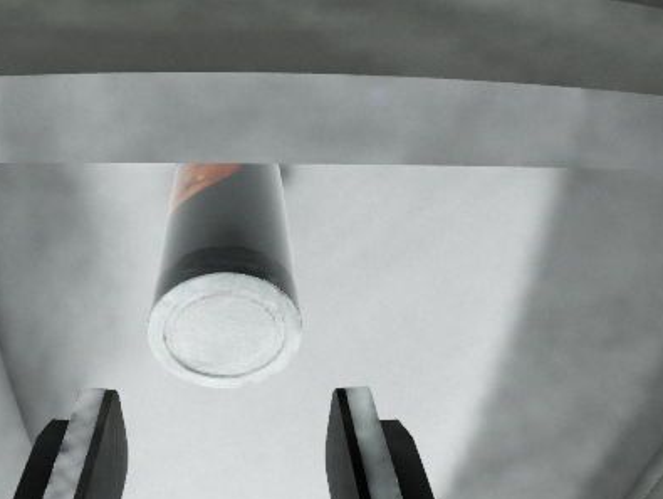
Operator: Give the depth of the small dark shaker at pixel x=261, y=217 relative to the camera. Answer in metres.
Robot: 0.171
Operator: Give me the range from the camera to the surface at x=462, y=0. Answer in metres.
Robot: 0.168
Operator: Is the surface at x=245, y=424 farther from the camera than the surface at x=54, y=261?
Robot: yes
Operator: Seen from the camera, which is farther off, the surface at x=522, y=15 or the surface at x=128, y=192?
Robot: surface at x=128, y=192
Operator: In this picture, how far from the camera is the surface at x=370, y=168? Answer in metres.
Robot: 0.237
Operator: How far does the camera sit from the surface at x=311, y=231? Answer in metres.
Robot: 0.249
